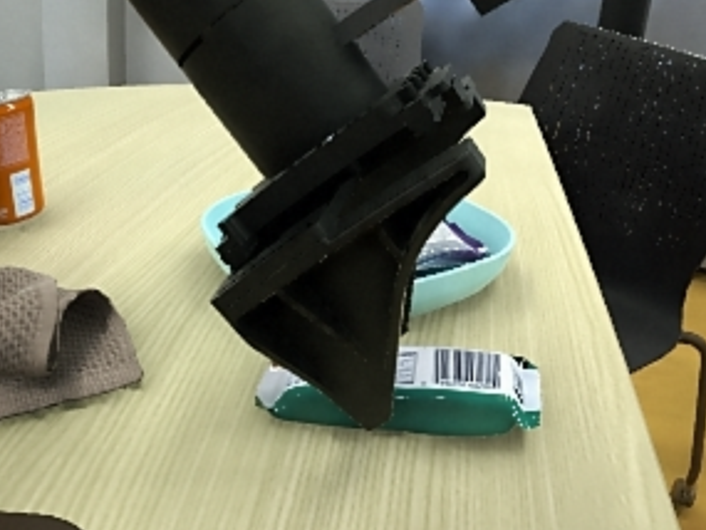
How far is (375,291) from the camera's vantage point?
0.230 metres

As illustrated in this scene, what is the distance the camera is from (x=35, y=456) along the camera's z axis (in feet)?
0.876

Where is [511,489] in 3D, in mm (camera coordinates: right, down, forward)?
(62, 90, 250)

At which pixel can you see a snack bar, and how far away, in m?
(499,382), 0.276 m

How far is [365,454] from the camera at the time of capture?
27.0 centimetres

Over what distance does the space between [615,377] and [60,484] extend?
27.4cm

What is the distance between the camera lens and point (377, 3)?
0.218 metres

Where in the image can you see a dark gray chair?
(657,281)

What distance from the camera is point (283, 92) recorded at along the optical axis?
219mm

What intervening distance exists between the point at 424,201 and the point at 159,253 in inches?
11.45

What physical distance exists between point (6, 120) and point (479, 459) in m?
0.435

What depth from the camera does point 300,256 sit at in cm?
20.8

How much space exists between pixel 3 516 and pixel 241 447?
0.493ft

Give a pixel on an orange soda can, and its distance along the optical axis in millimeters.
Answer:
[16,184], 494 millimeters

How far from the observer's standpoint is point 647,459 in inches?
10.36

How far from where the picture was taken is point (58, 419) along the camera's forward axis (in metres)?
0.291

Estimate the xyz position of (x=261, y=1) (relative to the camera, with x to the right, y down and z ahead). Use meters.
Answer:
(-0.034, -0.088, 0.212)
